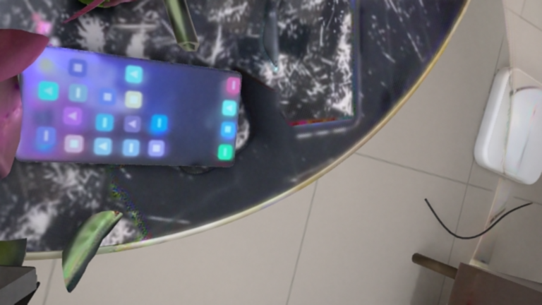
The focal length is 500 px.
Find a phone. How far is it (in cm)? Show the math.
Position in the image: (174, 107)
Edges: (126, 164), (131, 57)
Span in the image = √((131 - 126)² + (164 - 57)²) = 107 px
True span ≈ 6.6 cm
Distance from the camera = focal length · true span / span in the image = 500 · 6.6 / 107 = 30.8 cm
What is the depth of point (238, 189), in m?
0.37
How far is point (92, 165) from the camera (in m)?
0.32
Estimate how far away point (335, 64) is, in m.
0.40
